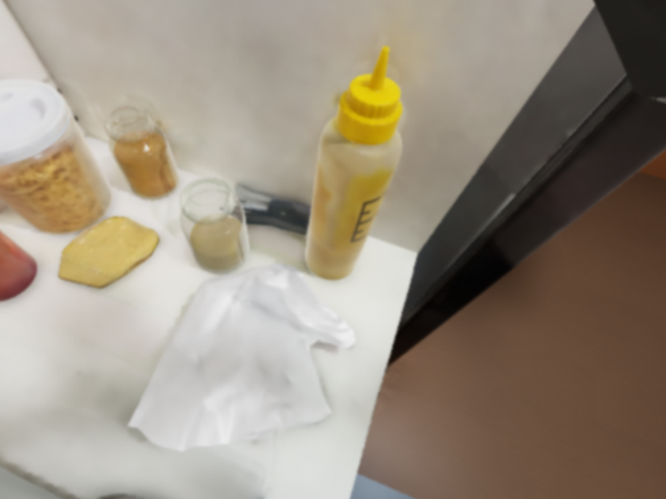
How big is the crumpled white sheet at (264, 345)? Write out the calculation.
Physical span ≈ 19.6 cm
Edges: (217, 444), (300, 272)
Span in the image = √((300 − 217)² + (444 − 272)²) = 191 px
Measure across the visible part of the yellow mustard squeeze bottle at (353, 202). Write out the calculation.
Physical span ≈ 7.2 cm
Edges: (313, 194), (379, 208)
Span in the image = √((379 − 313)² + (208 − 194)²) = 67 px
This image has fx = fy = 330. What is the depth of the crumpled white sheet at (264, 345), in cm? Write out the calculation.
Distance from the camera = focal length × physical span ÷ span in the image = 330 × 19.6 ÷ 191 = 33.9 cm
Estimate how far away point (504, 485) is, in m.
1.15
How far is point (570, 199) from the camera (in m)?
0.39
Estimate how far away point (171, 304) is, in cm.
45.1
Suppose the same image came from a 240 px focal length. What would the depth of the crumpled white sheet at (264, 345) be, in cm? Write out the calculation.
Distance from the camera = focal length × physical span ÷ span in the image = 240 × 19.6 ÷ 191 = 24.6 cm
